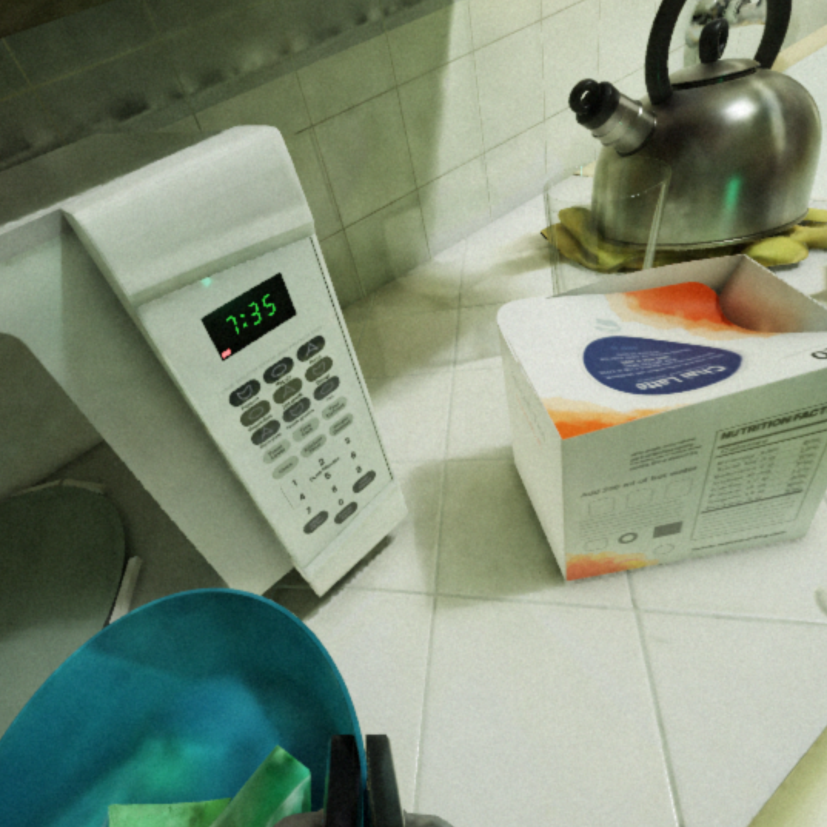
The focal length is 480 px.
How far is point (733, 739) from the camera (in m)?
0.21
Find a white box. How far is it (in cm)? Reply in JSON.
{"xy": [618, 365], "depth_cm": 24.3}
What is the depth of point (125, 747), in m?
0.18
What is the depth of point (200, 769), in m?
0.17
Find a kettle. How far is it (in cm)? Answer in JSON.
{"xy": [713, 157], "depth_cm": 41.5}
